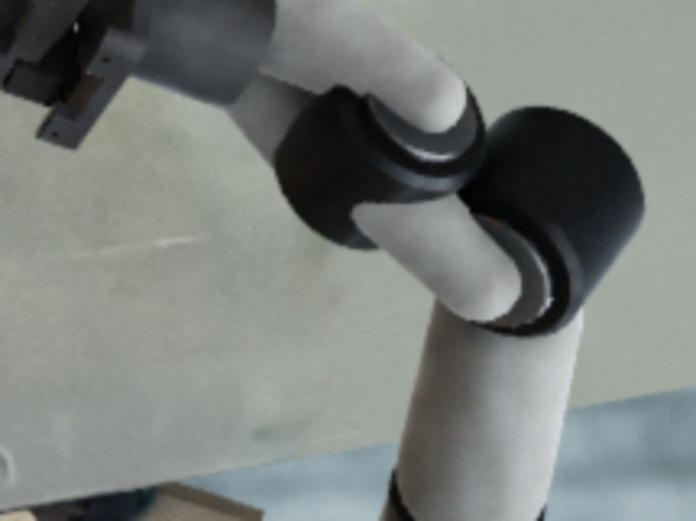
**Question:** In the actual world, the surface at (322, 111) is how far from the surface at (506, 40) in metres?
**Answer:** About 0.80 m.

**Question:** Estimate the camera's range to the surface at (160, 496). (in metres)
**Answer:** About 1.32 m.

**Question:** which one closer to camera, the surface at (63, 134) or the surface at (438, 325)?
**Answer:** The surface at (63, 134).

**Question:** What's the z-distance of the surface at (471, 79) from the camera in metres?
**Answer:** About 1.27 m.

